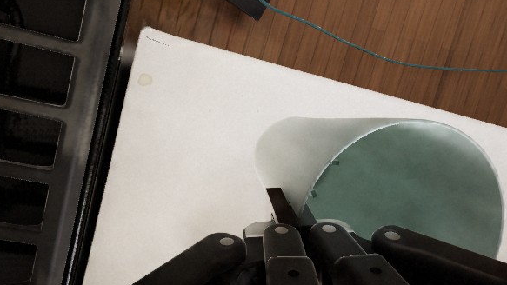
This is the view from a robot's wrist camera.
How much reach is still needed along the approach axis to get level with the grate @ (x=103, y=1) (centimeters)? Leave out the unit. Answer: 14.2
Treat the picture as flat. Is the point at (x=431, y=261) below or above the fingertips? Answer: below
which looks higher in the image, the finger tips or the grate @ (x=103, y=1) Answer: the grate @ (x=103, y=1)
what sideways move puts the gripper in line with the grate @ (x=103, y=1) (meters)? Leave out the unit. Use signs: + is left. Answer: 0.110
